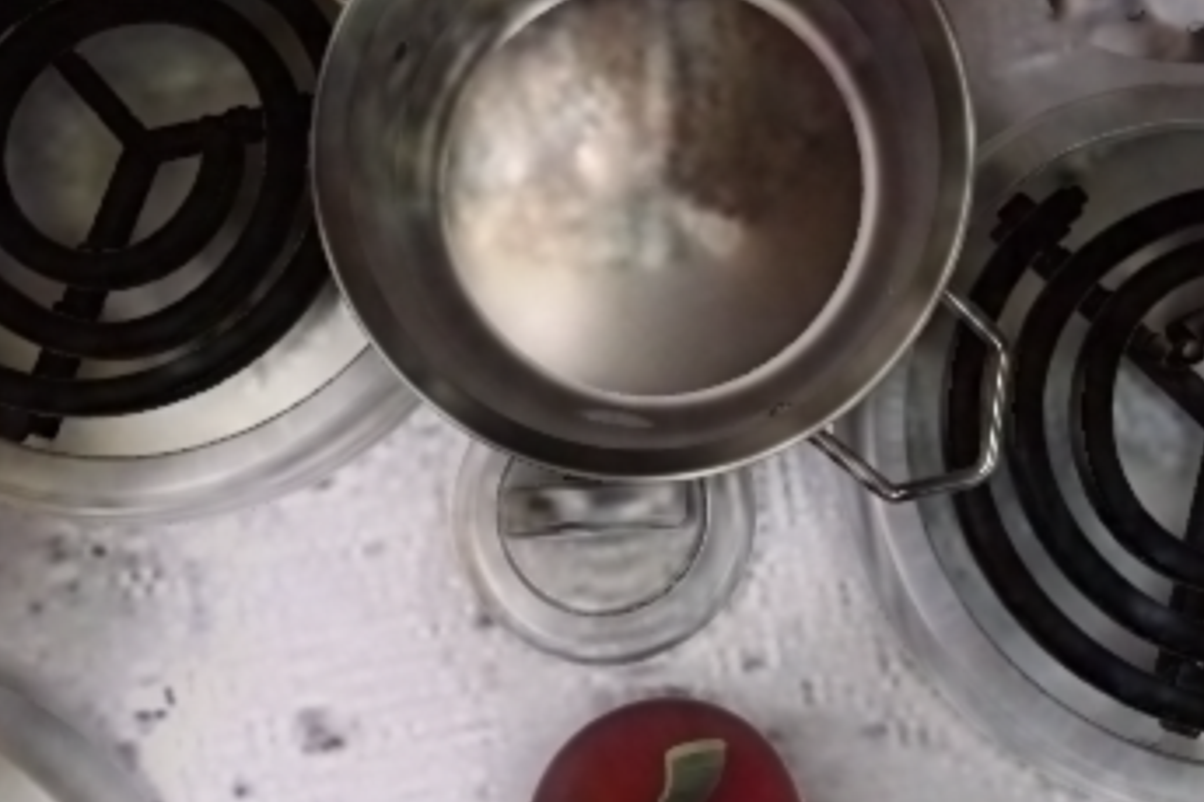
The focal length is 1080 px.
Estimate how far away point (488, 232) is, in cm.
19.2
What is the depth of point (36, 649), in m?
0.191
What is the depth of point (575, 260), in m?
0.191
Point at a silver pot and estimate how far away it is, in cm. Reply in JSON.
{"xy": [775, 92], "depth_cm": 19.1}
